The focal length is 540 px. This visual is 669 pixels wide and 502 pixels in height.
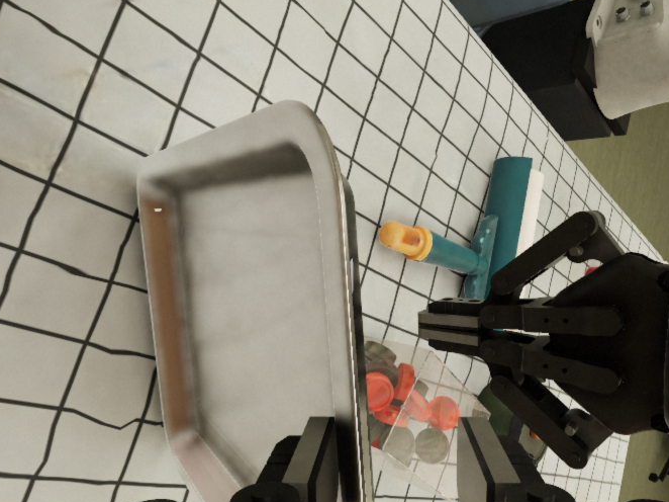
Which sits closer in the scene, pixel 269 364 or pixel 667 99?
pixel 269 364

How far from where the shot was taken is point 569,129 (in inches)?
31.67

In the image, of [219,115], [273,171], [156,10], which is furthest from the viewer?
[219,115]

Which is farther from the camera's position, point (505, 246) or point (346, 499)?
point (505, 246)

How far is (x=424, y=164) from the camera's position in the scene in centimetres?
50.3

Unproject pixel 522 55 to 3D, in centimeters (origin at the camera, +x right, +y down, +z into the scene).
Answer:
(27.8, -28.6, 78.3)

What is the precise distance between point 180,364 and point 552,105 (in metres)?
0.655

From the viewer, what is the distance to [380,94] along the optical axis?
0.462m

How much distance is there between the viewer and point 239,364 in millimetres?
240

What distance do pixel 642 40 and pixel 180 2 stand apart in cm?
58.0

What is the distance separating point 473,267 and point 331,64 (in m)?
0.227

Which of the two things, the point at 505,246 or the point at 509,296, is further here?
the point at 505,246

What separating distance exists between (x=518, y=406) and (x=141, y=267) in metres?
0.231

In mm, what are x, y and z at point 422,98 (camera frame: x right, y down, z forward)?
(82, -138, 495)

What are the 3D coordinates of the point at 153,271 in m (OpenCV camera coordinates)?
(-0.105, 0.013, 0.329)

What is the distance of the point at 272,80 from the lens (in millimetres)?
392

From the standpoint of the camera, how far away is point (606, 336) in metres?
0.232

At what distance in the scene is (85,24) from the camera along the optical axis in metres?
0.314

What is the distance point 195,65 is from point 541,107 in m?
0.583

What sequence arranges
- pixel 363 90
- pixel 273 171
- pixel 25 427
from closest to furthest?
pixel 273 171
pixel 25 427
pixel 363 90

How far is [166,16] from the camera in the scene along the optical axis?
0.341 meters

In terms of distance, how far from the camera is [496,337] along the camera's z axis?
0.270 meters

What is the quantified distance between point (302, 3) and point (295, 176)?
11.33 inches
